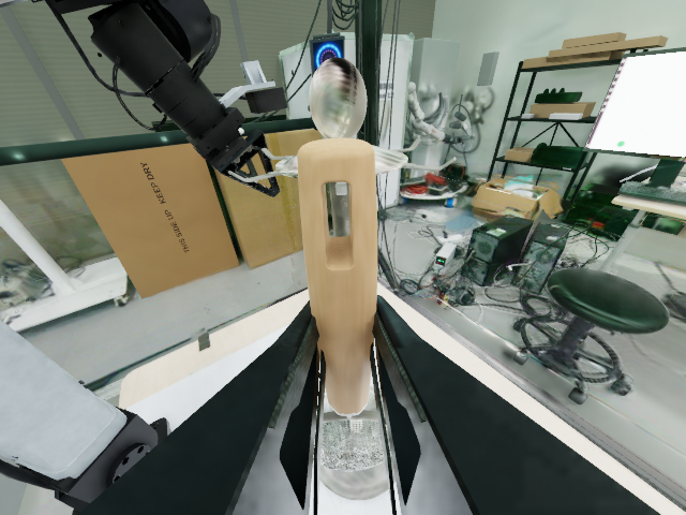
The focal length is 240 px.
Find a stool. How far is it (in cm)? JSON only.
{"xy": [622, 295], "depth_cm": 83.9}
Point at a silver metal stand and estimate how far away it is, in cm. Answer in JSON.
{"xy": [346, 111], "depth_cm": 12.9}
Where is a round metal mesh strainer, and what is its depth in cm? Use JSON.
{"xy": [346, 268], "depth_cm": 6.3}
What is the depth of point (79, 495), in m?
0.208
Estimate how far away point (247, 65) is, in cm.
30.7
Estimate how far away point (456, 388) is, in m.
0.046
